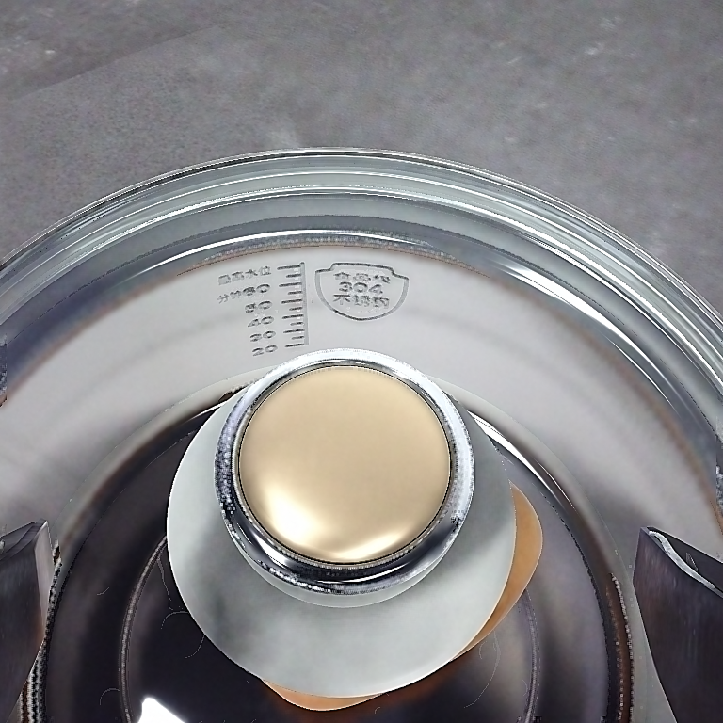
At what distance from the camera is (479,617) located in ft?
0.535

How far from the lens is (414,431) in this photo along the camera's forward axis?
0.149 meters

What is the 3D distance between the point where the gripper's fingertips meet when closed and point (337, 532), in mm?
7

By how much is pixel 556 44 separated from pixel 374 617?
15.76 inches

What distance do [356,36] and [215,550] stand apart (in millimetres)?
377

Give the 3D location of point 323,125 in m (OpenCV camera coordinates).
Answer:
(-0.020, -0.121, 0.442)

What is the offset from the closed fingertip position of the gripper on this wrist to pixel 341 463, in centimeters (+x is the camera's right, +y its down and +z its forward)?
(-0.1, -1.3, 1.1)

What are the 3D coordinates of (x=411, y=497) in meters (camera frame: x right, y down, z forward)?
(0.008, 0.023, 0.144)

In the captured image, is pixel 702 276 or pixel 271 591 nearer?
pixel 271 591

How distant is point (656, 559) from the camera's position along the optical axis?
12.3 centimetres

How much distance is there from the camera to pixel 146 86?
0.452 metres

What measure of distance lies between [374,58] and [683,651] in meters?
0.408

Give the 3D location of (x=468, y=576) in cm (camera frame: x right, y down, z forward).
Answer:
(2.1, 4.1, 16.6)

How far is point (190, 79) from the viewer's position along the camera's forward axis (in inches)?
17.93

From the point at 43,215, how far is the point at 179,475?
277mm

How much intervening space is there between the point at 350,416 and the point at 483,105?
13.44 inches

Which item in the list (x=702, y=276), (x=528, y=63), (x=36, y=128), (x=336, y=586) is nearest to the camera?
(x=336, y=586)

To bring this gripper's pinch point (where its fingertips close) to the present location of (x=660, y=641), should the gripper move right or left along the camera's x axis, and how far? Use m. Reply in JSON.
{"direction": "right", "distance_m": 0.044}

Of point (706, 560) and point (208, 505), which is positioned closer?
point (706, 560)

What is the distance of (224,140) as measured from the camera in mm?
435

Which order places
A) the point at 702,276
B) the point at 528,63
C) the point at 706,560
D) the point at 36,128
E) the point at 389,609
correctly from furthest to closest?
the point at 528,63 > the point at 36,128 > the point at 702,276 > the point at 389,609 > the point at 706,560

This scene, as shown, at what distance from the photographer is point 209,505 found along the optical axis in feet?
0.560

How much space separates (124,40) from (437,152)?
0.184 meters

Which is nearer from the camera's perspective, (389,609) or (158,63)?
(389,609)

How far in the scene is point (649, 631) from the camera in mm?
125

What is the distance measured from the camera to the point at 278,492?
143mm

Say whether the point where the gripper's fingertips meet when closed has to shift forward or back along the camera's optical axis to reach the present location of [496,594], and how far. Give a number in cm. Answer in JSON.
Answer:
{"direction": "forward", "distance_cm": 3.1}
